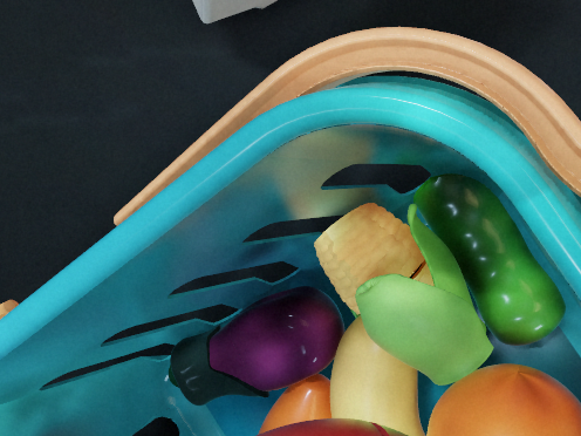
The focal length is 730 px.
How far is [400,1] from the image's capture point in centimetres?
27.3

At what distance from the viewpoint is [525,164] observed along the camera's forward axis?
0.14m

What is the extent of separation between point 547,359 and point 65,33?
0.25 m

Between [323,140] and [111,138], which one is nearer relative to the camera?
[323,140]

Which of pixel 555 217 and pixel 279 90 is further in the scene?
pixel 279 90

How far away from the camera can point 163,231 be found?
176mm

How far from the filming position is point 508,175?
140 millimetres

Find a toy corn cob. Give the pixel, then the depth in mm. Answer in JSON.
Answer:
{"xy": [411, 319], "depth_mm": 243}

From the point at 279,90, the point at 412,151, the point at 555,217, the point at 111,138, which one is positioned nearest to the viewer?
the point at 555,217

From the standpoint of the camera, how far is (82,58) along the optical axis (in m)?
0.33

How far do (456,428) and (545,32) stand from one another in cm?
14.2

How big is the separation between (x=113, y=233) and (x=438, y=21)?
0.502 ft

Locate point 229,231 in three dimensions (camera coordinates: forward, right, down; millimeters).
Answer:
(205, -17, 4)

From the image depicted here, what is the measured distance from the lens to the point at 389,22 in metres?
0.28

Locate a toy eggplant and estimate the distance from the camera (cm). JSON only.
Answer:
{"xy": [231, 359], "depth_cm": 29.3}

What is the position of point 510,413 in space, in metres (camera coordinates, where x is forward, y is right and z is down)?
(0.232, 0.071, 0.063)

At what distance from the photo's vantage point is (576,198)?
155 millimetres

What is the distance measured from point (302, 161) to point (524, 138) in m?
0.06

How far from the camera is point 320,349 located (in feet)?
0.91
